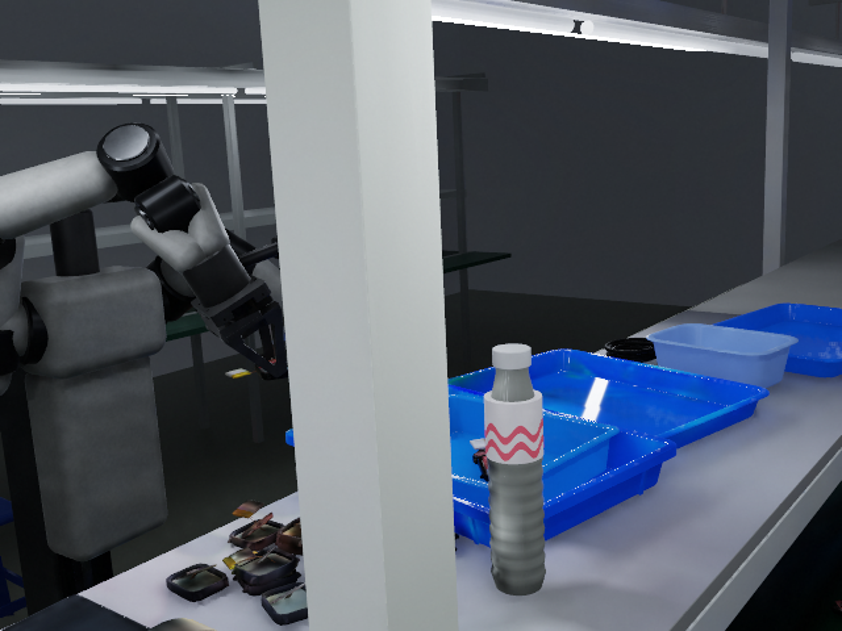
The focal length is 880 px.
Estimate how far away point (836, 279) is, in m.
1.876
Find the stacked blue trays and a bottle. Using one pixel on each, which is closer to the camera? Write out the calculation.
Stacked blue trays: pixel (609, 488), depth ≈ 78.3 cm
Bottle: pixel (512, 456), depth ≈ 63.4 cm
Comparison: 63.4 < 78.3
Closer to the camera: bottle
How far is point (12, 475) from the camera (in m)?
1.391
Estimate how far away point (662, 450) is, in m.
0.817
